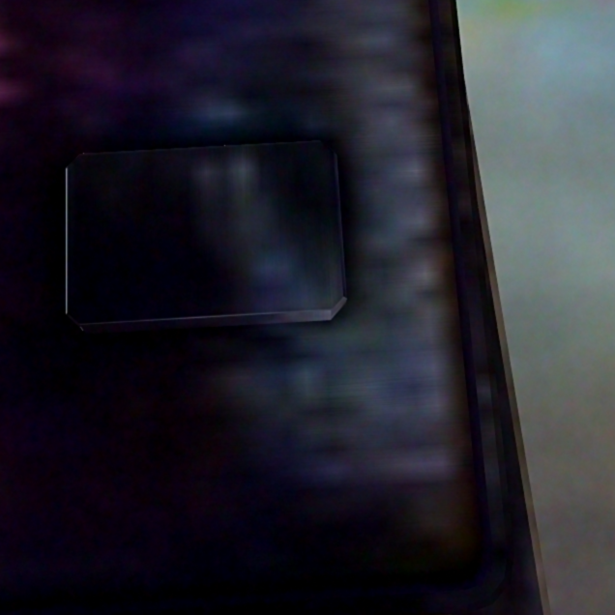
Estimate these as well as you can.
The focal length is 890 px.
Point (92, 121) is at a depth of 0.113 m.
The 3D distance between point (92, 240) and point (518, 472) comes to 0.092 m.
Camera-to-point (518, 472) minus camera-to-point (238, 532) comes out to 0.058 m.
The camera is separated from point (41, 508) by 0.103 m.
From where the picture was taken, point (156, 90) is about 0.114 m away.
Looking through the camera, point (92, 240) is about 0.105 m away.
